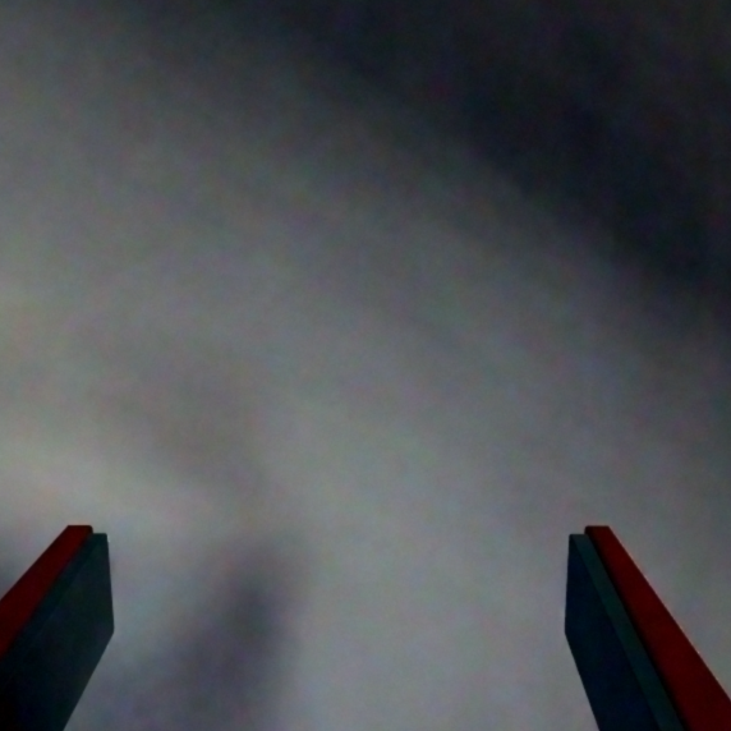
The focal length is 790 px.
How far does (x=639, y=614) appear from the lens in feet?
0.38

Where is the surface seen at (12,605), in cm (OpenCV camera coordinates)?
(-5.1, 3.3, 12.0)

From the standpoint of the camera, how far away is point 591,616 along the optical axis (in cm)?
12.6

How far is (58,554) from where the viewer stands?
132mm

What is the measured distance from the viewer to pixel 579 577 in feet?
0.43

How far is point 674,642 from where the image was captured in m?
0.11

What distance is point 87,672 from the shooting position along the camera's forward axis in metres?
0.13

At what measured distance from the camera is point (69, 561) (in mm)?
132

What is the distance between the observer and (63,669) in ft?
0.41

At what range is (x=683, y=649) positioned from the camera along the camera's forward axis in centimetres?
10.9
